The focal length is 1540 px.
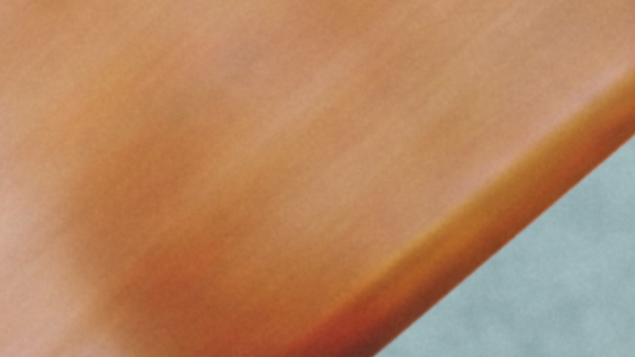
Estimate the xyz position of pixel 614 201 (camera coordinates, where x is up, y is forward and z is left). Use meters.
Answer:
(-0.018, 1.104, -0.215)

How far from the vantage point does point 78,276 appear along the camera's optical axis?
0.236 meters

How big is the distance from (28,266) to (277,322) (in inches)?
1.50

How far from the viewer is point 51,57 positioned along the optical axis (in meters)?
0.215

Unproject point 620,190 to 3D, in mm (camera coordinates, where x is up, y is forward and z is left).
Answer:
(-9, 1098, -218)

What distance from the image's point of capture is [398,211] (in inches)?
8.93

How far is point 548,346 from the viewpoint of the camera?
1.181 meters

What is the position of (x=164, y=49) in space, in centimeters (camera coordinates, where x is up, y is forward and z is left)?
(1.8, 21.4, 2.1)

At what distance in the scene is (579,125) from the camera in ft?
0.711

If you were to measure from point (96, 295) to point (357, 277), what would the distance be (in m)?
0.039

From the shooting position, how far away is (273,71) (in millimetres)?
215

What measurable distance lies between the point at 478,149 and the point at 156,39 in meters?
0.048

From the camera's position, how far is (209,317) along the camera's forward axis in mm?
239

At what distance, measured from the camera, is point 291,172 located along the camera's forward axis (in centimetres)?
22.4

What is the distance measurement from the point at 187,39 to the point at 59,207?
35 millimetres

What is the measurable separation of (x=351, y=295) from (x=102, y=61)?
53mm

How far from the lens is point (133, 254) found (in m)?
0.234

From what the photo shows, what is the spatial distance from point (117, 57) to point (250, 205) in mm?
30
